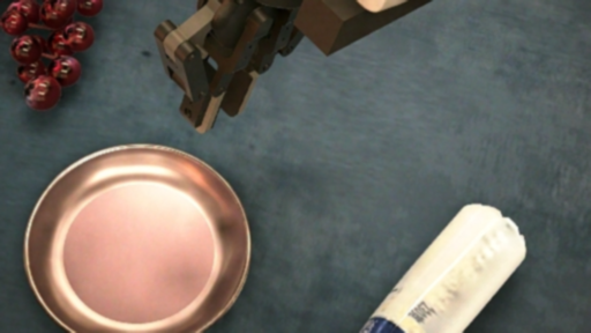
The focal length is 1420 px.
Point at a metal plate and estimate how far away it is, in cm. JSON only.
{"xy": [139, 267], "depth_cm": 88.0}
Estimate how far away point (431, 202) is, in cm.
91.2
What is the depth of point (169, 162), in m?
0.91
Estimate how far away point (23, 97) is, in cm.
93.1
